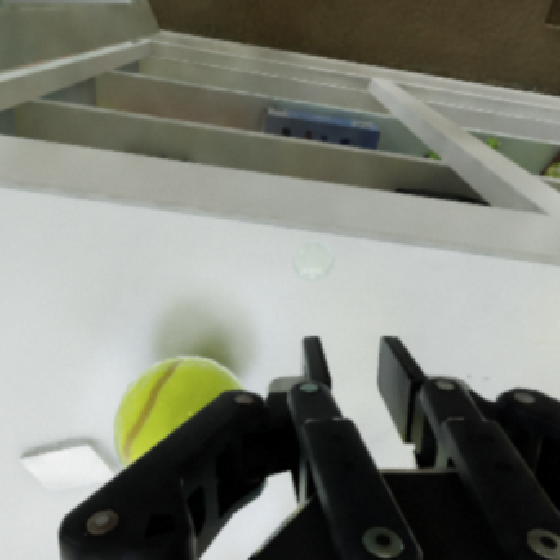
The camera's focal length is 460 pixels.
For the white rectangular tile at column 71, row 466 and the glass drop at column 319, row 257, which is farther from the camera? The white rectangular tile
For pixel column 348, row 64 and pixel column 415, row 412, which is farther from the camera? Pixel column 348, row 64
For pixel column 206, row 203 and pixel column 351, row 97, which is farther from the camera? Pixel column 351, row 97
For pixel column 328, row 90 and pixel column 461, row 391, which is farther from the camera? Pixel column 328, row 90
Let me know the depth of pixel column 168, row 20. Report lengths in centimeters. 110.8cm
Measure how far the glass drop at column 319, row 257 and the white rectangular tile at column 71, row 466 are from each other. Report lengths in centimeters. 20.4cm
